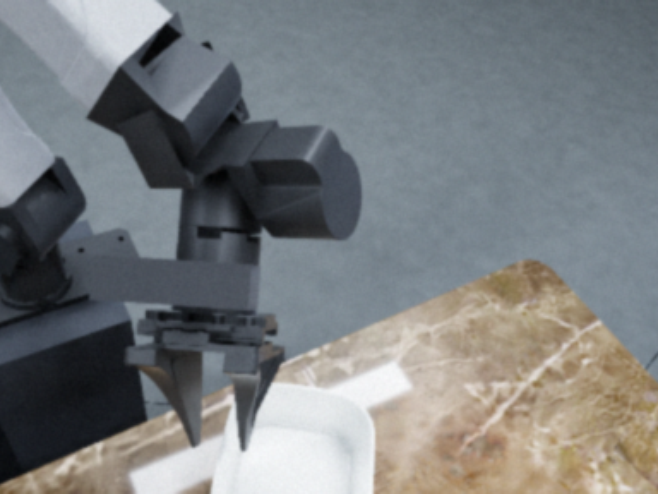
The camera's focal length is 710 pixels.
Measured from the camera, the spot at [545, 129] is two hundred sixteen centimetres away.
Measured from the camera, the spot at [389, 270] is one hundred seventy-two centimetres away.
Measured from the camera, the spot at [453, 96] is two hundred twenty-one centimetres away.
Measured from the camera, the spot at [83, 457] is fifty-eight centimetres away.
